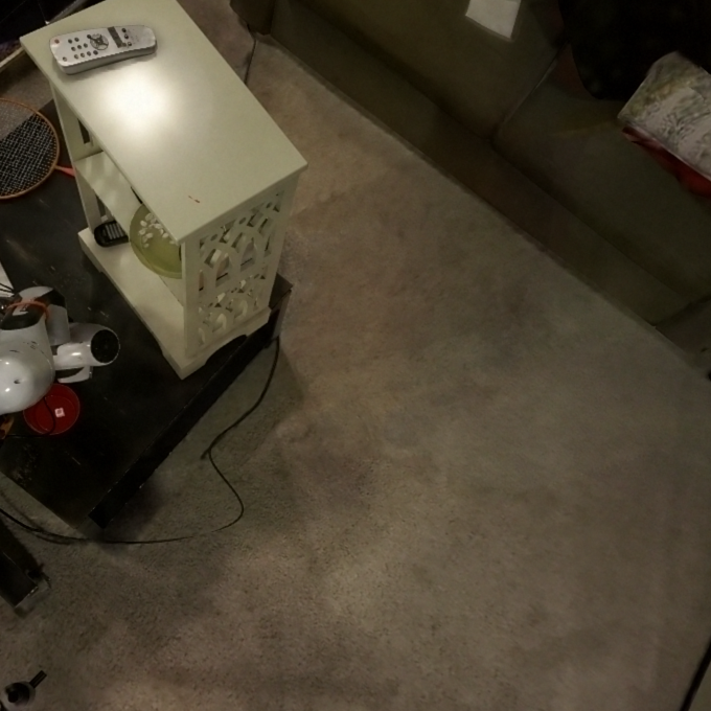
how far the silver remote located at <117, 48> from the white cupboard located at <176, 97>
0.11 m.
What's the range from the camera to the yellow green plate located at <160, 265>?
1.48 m.
i need the depth for the badminton racket located at <46, 120>
1.96 m.
how far the yellow green plate located at <160, 265> from the badminton racket located at <46, 120>
0.76 m.
What's the camera's distance to the silver remote located at <117, 48>?
1.21 m.
How far off is point <507, 92> from whoever took this picture?
2.28 m.
